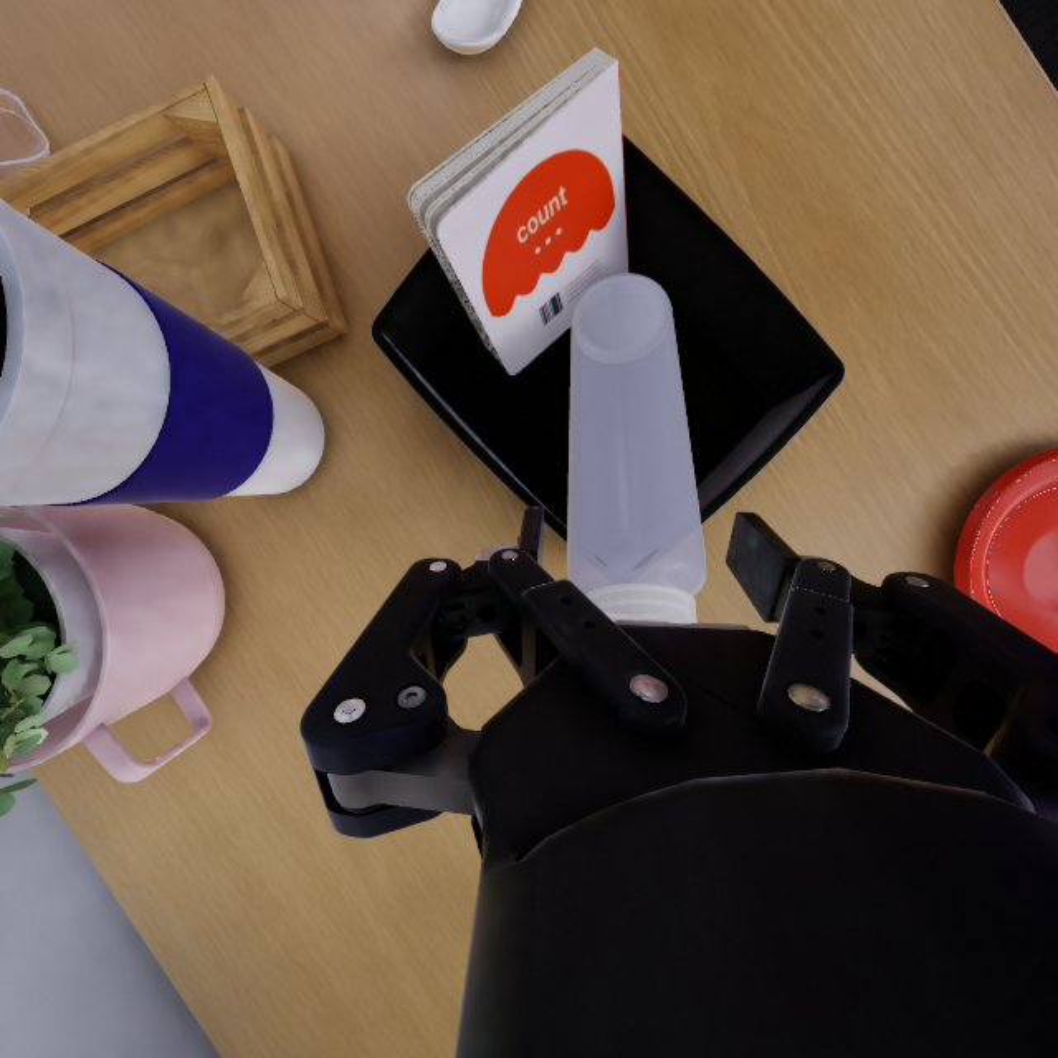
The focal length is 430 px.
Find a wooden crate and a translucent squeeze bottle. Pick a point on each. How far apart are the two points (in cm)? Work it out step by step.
Wooden crate: pixel (214, 228), depth ≈ 25.6 cm
Translucent squeeze bottle: pixel (633, 364), depth ≈ 17.6 cm
Gap in the image plane ≈ 25.4 cm
Depth gap = 25.6 - 17.6 = 8.0 cm
Distance = √(gap in the image plane² + depth gap²) = √(25.4² + 8.0²) = 26.6 cm
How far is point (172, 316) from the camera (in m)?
0.153
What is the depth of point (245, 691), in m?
0.272
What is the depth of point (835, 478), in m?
0.247
